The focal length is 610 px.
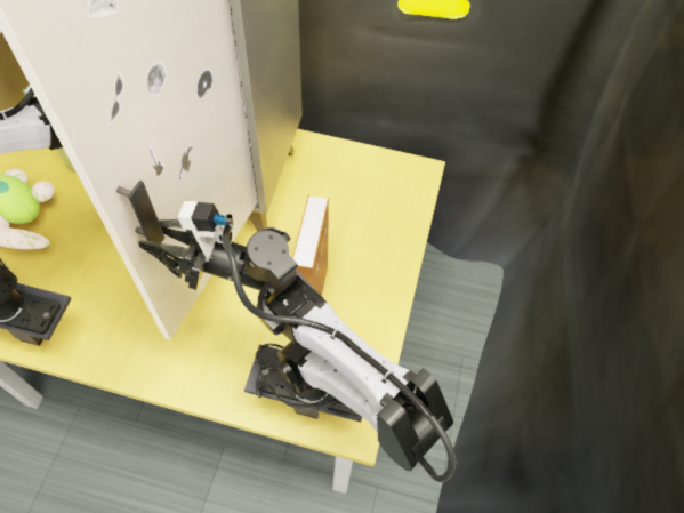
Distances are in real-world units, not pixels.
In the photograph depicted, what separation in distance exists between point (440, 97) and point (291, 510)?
1.302 meters

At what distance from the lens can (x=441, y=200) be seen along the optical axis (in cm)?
224.3

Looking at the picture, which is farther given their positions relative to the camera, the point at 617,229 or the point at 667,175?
the point at 617,229

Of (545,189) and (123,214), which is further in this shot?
(545,189)

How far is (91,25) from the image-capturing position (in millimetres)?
672

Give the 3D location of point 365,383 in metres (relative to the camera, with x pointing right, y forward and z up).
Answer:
(0.032, 0.822, -0.170)

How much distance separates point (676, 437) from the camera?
1.012m

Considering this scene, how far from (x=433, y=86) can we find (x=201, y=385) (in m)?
1.021

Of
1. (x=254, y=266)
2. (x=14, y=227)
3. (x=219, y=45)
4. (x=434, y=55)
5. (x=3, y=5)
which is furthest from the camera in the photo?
(x=434, y=55)

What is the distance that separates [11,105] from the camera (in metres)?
1.553

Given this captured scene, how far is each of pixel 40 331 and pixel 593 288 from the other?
1200mm

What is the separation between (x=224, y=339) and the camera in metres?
1.340

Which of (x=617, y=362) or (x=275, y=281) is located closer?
(x=275, y=281)

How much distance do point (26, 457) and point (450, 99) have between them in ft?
5.562

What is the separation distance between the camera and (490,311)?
7.347ft

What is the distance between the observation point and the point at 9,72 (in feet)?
4.946

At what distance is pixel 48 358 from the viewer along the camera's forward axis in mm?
1305

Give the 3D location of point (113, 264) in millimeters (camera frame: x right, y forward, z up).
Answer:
(-533, 1430, -19)

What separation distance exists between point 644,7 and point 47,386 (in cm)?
203.1

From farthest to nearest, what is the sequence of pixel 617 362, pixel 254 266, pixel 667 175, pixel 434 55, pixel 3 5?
pixel 434 55
pixel 617 362
pixel 667 175
pixel 254 266
pixel 3 5

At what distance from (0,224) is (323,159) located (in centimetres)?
78.7

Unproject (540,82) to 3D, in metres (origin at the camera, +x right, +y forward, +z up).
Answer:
(0.523, 1.625, 0.457)

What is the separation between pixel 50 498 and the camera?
6.096 feet
